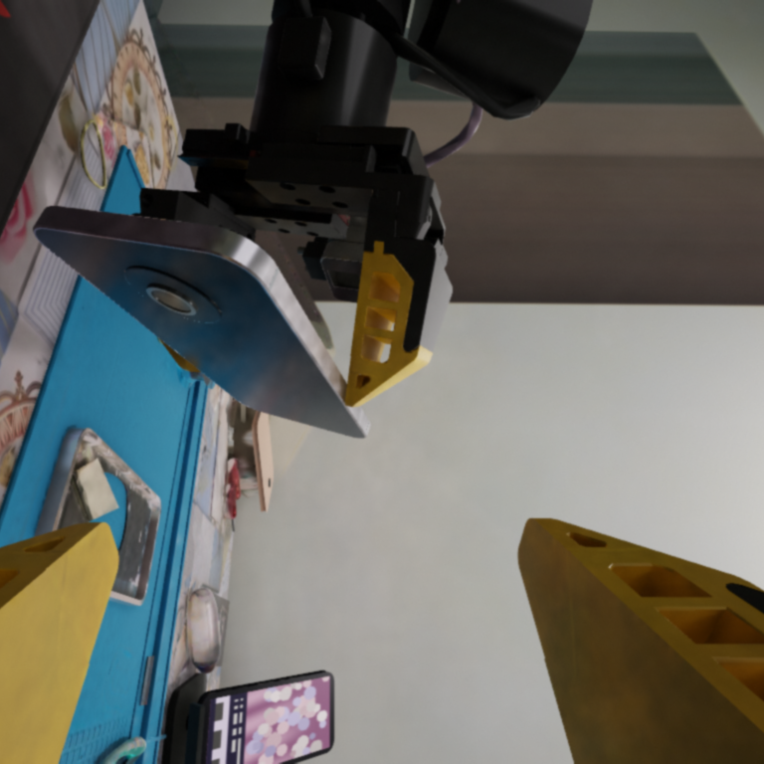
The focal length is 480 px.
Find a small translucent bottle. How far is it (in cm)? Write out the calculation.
Location: (204, 617)
Opposite edges: (200, 588), (206, 673)
Size in the image = √((206 − 200)² + (673 − 588)²) = 85 px
Actual size ≈ 9.1 cm
Distance from the camera = focal length × actual size / size in the image = 480 × 9.1 / 85 = 51.4 cm
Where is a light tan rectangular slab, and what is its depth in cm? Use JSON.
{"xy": [265, 491], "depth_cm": 65.7}
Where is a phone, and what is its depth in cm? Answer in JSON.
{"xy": [295, 714], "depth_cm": 48.6}
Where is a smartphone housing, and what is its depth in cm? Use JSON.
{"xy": [268, 367], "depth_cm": 18.2}
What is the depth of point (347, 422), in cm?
22.2
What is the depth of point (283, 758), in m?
0.465
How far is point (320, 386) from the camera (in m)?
0.182
